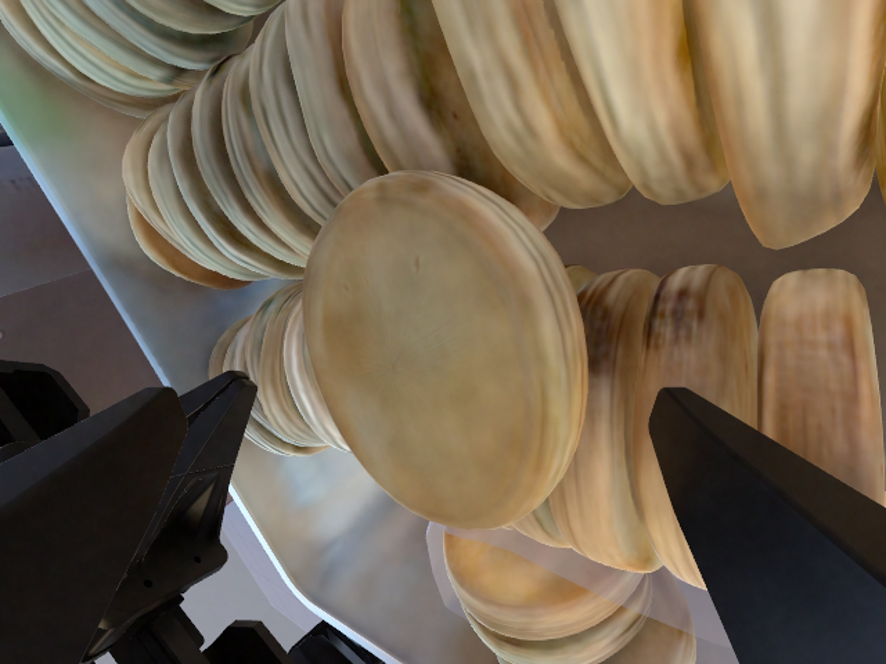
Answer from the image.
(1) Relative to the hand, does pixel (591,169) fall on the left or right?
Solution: right
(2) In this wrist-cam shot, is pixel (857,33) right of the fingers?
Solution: yes
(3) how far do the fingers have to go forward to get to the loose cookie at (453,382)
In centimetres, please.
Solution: 1.9 cm
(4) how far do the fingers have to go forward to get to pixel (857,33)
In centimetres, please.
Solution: 1.5 cm
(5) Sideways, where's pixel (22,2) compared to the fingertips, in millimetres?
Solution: 189 mm to the left
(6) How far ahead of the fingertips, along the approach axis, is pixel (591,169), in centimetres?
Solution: 5.5 cm
